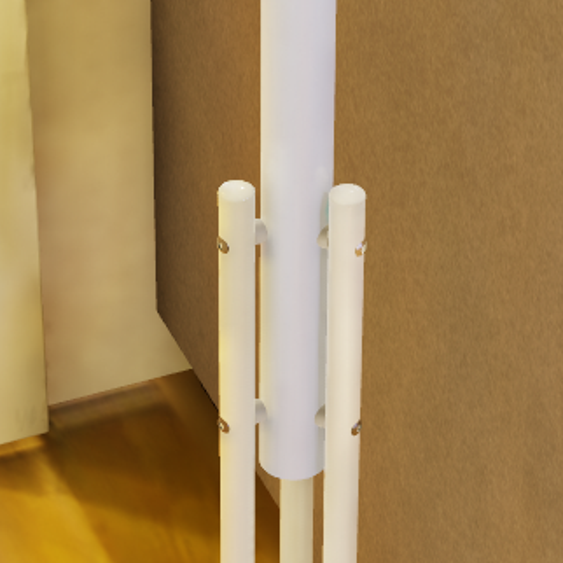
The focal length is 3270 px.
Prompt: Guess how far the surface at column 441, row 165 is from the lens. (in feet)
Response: 5.9 feet

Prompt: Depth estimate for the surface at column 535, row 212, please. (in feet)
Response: 5.6 feet

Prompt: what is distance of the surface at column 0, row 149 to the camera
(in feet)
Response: 7.4 feet

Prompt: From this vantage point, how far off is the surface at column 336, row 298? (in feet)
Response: 5.7 feet

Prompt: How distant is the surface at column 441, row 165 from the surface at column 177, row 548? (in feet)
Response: 1.9 feet

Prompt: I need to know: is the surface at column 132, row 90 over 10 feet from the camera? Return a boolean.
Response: False

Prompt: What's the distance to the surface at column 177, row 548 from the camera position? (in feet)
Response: 7.6 feet

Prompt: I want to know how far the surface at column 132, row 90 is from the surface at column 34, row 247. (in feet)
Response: 0.4 feet

